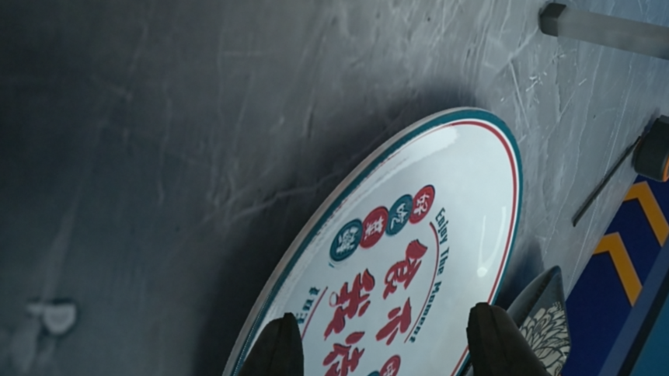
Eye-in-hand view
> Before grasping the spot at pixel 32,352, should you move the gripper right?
no
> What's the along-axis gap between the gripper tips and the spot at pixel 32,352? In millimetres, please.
Approximately 31 mm.
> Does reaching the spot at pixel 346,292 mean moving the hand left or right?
Left, no doubt.
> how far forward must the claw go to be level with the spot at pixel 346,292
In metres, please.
Close to 0.10 m.
